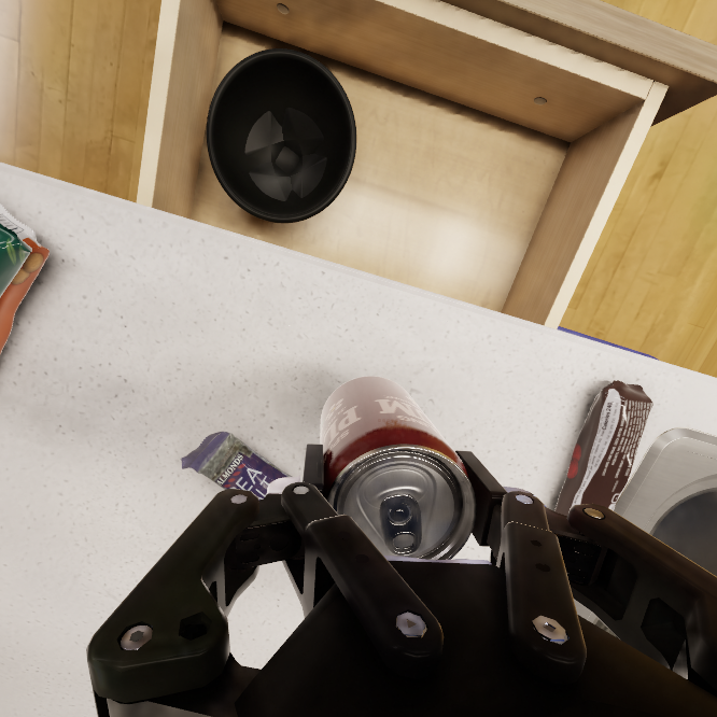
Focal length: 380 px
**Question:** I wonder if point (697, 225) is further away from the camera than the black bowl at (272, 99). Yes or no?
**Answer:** Yes.

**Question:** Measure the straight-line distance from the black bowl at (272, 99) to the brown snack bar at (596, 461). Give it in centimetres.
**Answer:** 39.5 centimetres.

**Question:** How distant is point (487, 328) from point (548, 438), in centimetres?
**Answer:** 10.2 centimetres.

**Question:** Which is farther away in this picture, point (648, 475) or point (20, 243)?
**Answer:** Point (648, 475).

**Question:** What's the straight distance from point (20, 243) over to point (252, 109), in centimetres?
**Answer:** 23.4 centimetres.

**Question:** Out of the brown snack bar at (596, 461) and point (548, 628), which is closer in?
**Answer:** Point (548, 628).

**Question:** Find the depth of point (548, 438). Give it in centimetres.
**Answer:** 30.4 centimetres.

